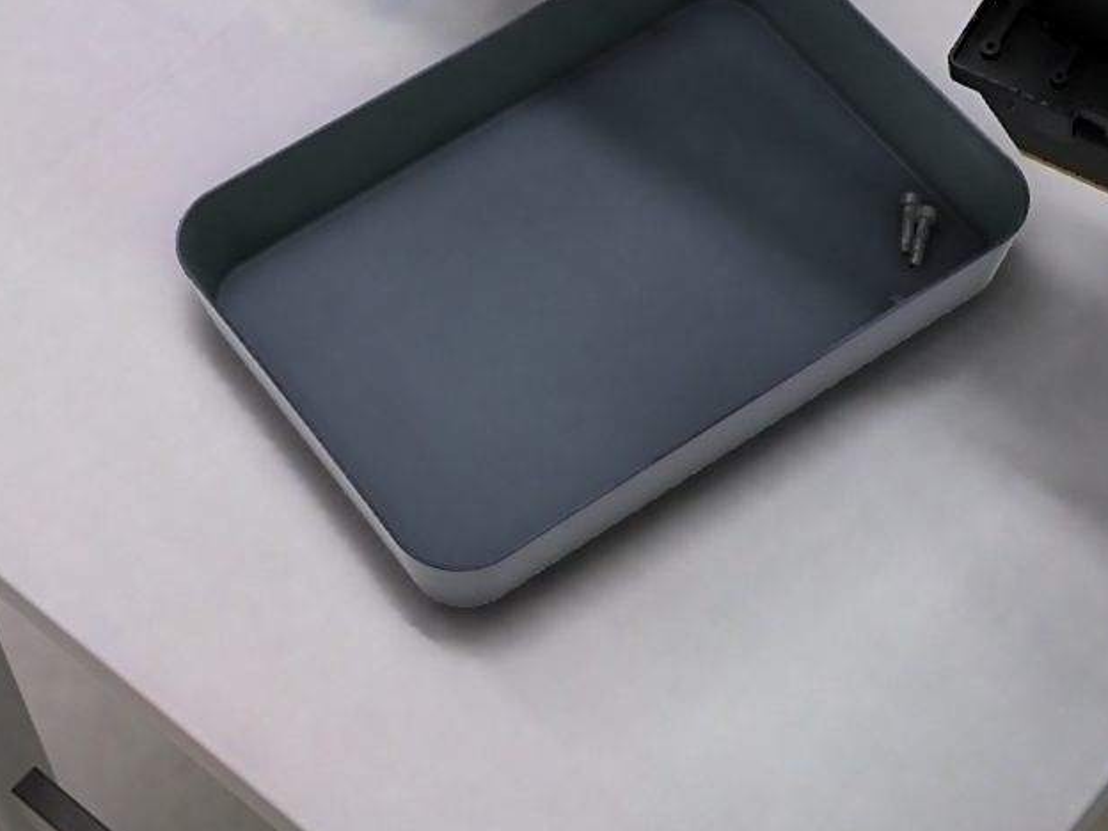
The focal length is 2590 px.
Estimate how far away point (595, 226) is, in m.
0.960
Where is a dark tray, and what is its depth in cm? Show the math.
Position in the image: (727, 219)
Edges: (297, 429), (897, 47)
Size in pixels = √((897 - 297)² + (429 - 47)²) = 711 px
Physical size ≈ 26.3 cm
Depth = focal length · physical size / size in pixels = 2590 · 26.3 / 711 = 95.8 cm
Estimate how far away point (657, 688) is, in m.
0.862
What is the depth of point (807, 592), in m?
0.879
